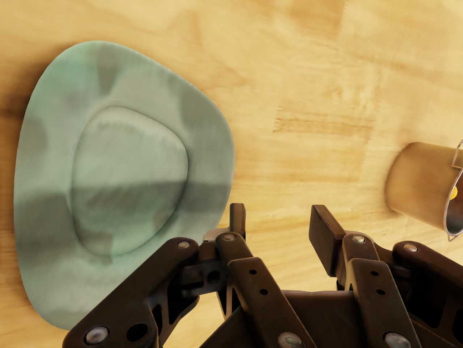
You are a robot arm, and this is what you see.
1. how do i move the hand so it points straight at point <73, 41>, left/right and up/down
Translate 109 mm to the left and 95 mm up.
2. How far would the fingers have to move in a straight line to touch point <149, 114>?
roughly 98 mm
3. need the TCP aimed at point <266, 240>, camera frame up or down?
Down from the camera's view.
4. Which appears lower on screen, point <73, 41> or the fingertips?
The fingertips are lower in the picture.
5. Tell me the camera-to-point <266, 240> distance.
Estimated at 278 mm.
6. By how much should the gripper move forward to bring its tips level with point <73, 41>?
17 mm or so.
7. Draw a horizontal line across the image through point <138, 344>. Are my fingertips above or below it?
In the image, the fingertips are above point <138, 344>.
